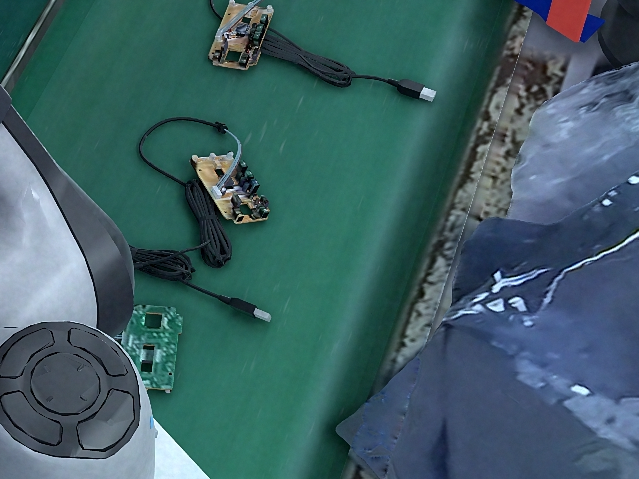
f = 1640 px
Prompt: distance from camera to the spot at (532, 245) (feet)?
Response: Approx. 4.4 feet.

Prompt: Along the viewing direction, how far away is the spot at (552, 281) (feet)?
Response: Approx. 4.4 feet.

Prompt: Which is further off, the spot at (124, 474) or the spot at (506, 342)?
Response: The spot at (506, 342).

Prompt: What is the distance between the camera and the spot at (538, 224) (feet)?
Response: Approx. 4.5 feet.

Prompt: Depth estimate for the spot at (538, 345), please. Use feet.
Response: Approx. 4.3 feet.

